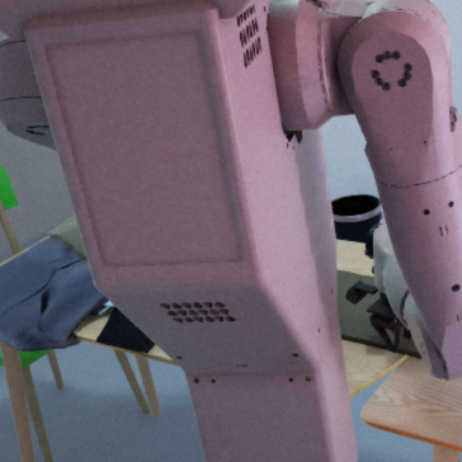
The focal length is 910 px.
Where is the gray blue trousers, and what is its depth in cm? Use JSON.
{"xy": [38, 297], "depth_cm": 209.9}
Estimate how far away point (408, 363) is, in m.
1.727
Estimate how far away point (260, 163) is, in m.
0.911
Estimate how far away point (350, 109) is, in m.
1.031
